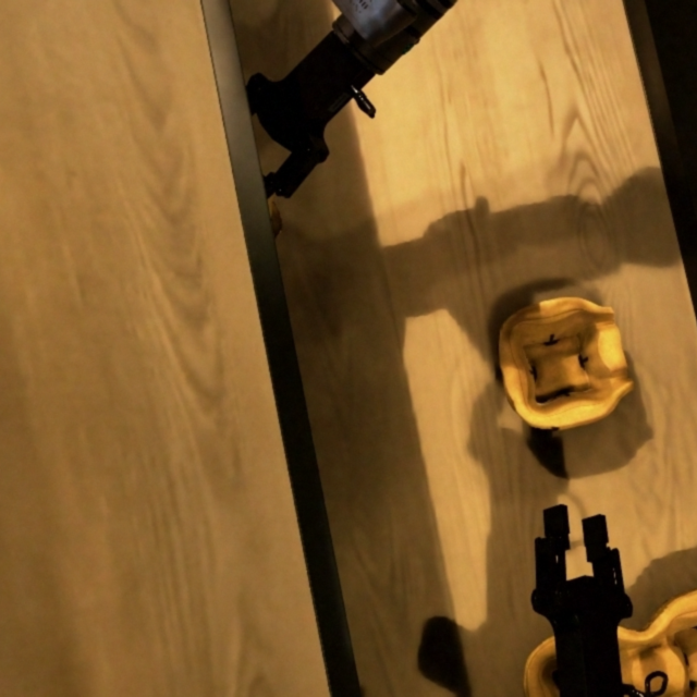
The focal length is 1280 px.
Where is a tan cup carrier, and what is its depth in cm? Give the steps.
Position in the image: (550, 364)
Opposite edges: (545, 300), (580, 424)
Span in pixels = √((580 - 545)² + (424 - 300)²) = 129 px
Real span ≈ 11.4 cm
Distance from the camera = focal length · real span / span in pixels = 1280 · 11.4 / 129 = 113.1 cm
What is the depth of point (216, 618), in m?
0.835
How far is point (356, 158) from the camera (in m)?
1.195
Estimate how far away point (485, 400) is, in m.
1.171
